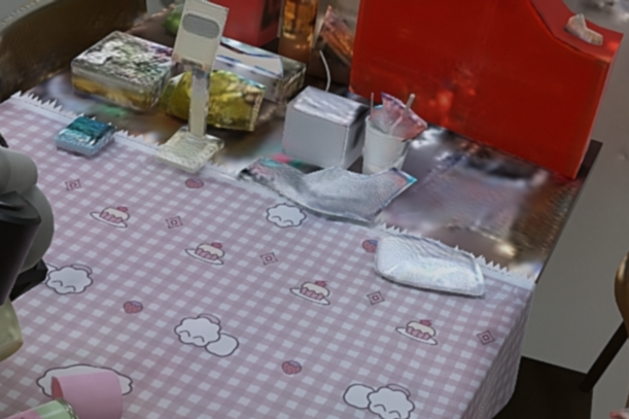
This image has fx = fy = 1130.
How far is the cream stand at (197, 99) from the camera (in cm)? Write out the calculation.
Real size ≈ 24.6 cm
Opposite edges: (185, 170), (214, 4)
Size in the image = √((214 - 185)² + (170 - 4)²) = 169 px
Distance = focal length × real size / size in the image = 1130 × 24.6 / 169 = 164.5 cm
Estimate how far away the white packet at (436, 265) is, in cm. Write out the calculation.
Real size ≈ 14.9 cm
Opposite edges: (375, 253), (481, 274)
Size in the image = √((481 - 375)² + (274 - 253)²) = 108 px
Distance = focal length × real size / size in the image = 1130 × 14.9 / 108 = 155.9 cm
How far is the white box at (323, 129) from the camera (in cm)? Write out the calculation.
Real size ≈ 11.4 cm
Opposite edges: (312, 163), (336, 94)
Size in the image = √((336 - 312)² + (163 - 94)²) = 73 px
Distance = focal length × real size / size in the image = 1130 × 11.4 / 73 = 176.5 cm
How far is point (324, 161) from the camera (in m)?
1.75
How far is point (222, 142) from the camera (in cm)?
175.0
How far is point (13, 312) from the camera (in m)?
1.15
